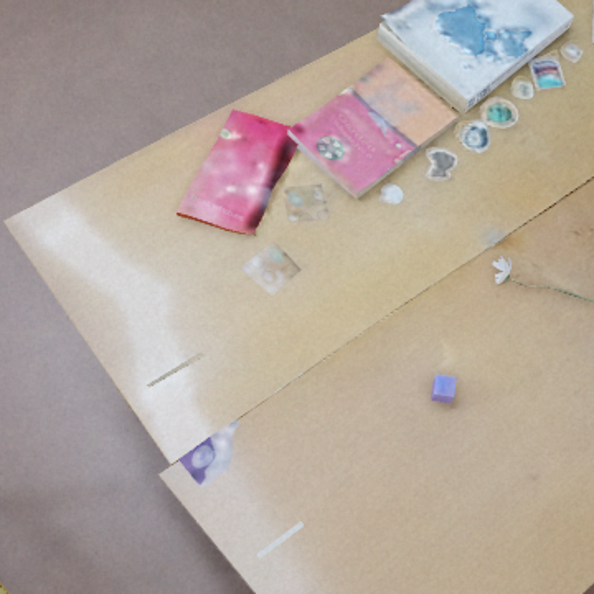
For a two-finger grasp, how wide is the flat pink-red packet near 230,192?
about 0.4 ft
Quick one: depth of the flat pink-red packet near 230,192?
about 4.1 ft
